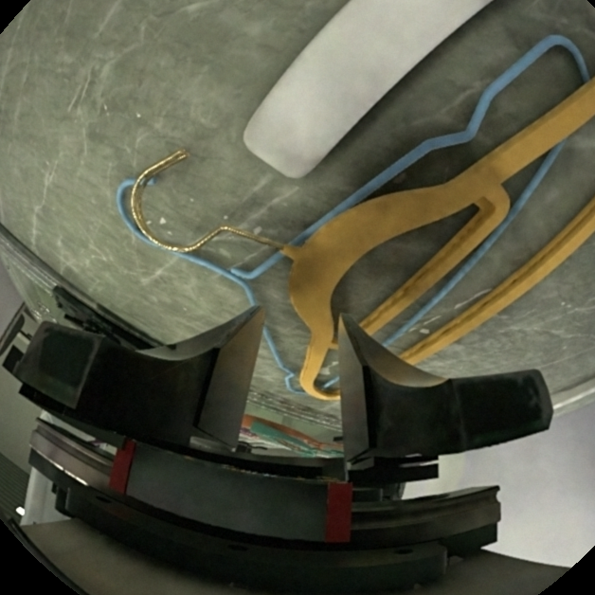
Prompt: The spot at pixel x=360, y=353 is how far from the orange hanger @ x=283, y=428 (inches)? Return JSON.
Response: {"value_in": 20.6}

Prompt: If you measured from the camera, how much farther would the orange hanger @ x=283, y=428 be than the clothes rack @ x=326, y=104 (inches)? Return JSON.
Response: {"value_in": 18.4}

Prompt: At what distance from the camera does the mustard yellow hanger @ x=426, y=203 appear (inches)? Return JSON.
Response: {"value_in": 3.7}

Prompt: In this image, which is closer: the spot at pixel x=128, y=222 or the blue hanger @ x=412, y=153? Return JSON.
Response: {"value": "blue hanger @ x=412, y=153"}

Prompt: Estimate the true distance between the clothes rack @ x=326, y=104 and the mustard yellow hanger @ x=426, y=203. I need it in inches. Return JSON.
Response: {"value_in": 2.1}

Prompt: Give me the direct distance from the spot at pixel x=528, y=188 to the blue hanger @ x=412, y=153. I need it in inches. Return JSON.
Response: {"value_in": 2.5}

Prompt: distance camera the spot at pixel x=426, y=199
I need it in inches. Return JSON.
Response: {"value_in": 3.6}

